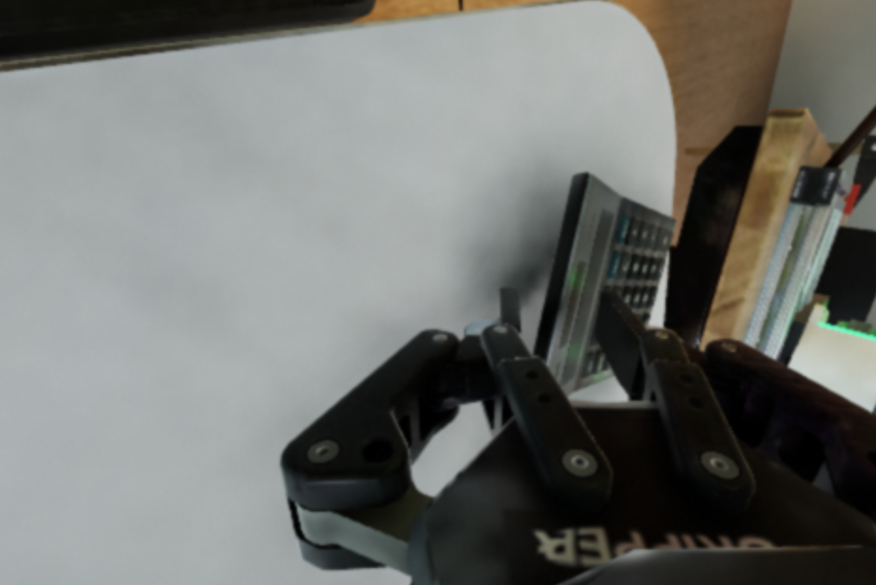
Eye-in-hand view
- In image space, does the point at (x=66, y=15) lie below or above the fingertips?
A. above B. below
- A
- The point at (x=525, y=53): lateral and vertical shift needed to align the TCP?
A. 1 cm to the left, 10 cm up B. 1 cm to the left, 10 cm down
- A
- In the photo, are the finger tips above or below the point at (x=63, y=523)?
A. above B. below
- A
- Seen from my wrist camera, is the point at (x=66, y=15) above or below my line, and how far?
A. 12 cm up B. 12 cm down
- A
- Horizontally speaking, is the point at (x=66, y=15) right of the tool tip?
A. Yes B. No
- B
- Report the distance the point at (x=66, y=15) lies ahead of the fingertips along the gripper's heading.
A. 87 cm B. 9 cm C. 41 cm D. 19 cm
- B
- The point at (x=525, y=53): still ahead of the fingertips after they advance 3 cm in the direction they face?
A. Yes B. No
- B
